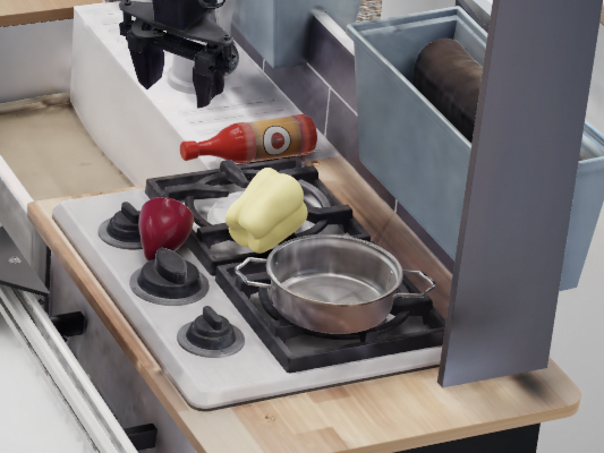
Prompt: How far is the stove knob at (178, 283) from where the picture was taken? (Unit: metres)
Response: about 2.00 meters

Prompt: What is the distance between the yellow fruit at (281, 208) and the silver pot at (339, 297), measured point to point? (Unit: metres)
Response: about 0.09 meters

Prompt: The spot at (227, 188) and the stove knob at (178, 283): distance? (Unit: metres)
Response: about 0.17 meters

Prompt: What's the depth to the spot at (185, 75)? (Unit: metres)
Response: about 2.32 meters

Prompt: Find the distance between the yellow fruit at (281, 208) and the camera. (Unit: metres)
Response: about 2.03 meters

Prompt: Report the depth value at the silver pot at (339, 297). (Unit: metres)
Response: about 1.99 meters

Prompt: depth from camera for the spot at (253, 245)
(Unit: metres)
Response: about 2.04 meters

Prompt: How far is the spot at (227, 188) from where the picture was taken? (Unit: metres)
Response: about 2.16 meters

